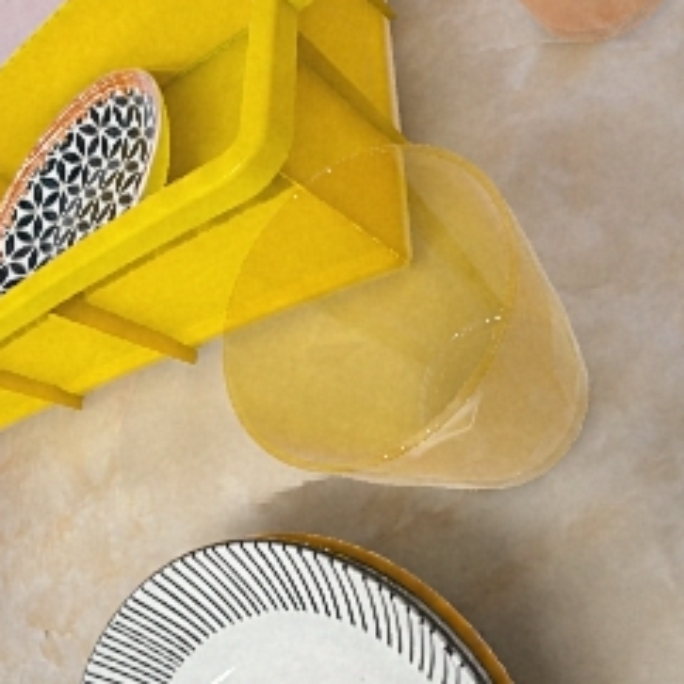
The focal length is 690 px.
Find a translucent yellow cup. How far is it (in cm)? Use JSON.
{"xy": [326, 332], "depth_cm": 21.1}
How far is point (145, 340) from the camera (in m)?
0.30
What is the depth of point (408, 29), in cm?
31.2
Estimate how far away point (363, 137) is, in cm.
26.4
